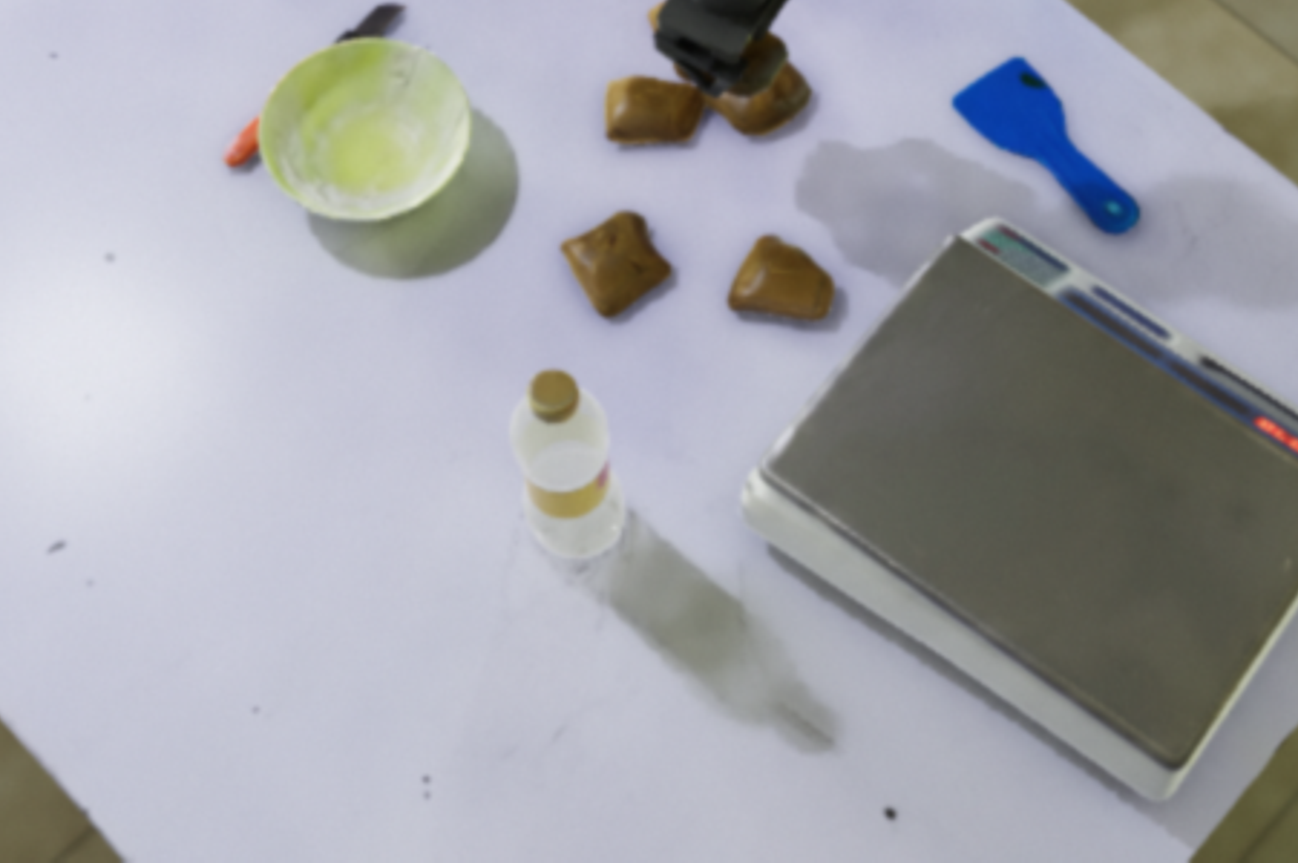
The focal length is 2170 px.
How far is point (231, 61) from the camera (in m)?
1.73
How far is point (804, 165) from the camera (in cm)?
171.1
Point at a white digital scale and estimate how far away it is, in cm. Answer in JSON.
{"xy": [991, 539], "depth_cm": 144.5}
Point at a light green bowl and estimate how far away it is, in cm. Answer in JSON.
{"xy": [413, 113], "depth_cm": 170.1}
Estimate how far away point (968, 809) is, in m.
1.47
